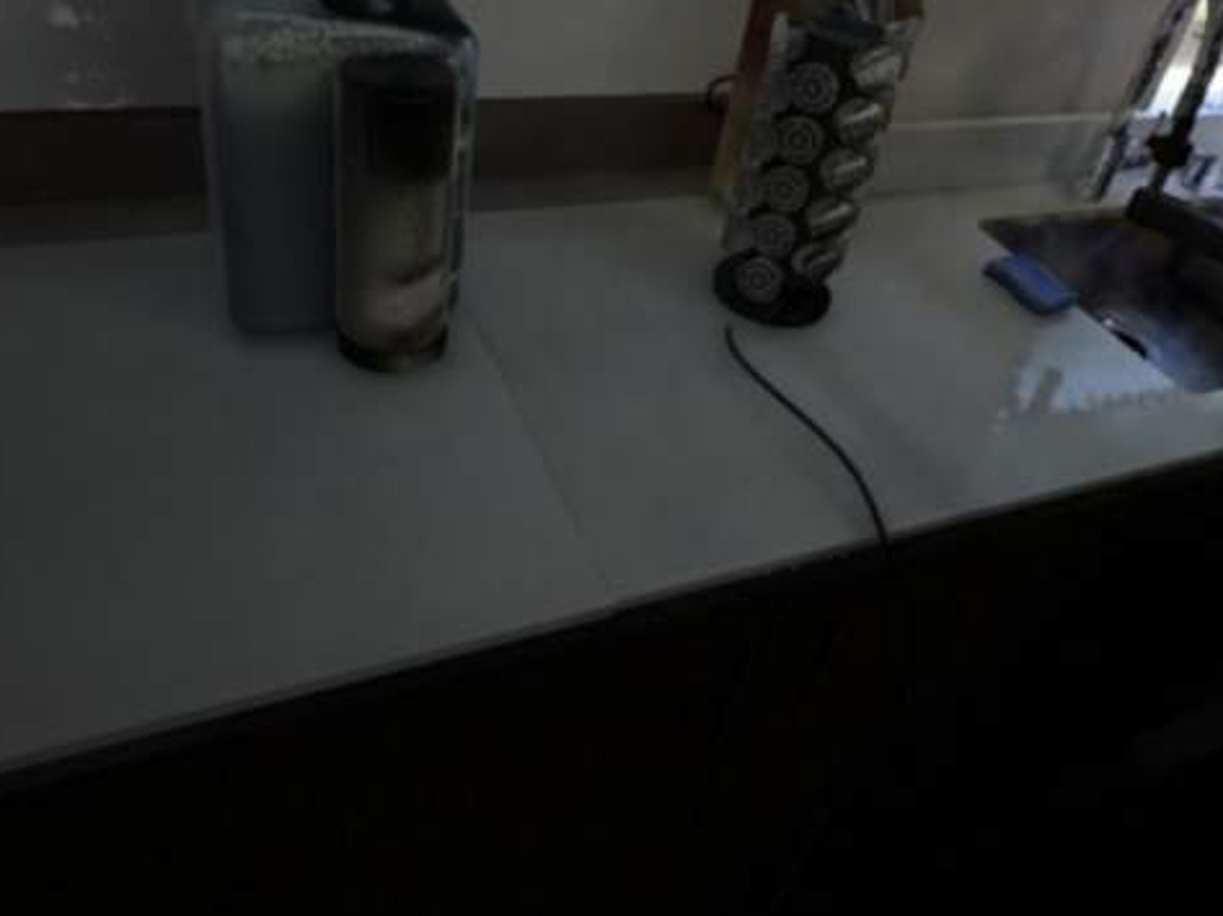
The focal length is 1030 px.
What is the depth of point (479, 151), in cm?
135.9
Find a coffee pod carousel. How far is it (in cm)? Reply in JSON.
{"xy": [797, 216], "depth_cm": 114.3}
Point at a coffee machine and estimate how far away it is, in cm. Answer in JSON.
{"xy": [378, 252], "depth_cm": 94.6}
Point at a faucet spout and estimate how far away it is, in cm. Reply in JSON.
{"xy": [1180, 3], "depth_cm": 145.6}
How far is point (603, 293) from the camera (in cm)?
120.3
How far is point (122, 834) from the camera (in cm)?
78.7
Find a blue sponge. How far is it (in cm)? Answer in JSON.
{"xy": [1053, 296], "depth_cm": 132.7}
